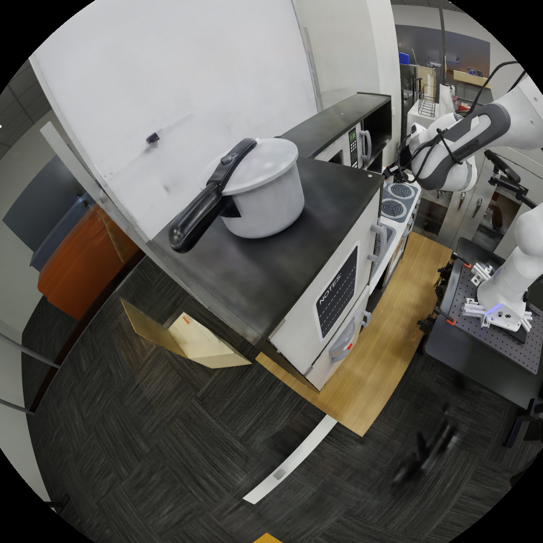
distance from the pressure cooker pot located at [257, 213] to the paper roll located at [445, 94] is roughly 1.20 m
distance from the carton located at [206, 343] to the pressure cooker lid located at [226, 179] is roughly 1.14 m
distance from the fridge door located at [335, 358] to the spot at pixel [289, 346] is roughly 0.42 m
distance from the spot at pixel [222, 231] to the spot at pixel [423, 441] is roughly 1.43 m
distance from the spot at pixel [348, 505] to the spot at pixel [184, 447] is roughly 1.09 m
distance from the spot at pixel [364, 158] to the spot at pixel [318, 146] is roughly 0.25 m
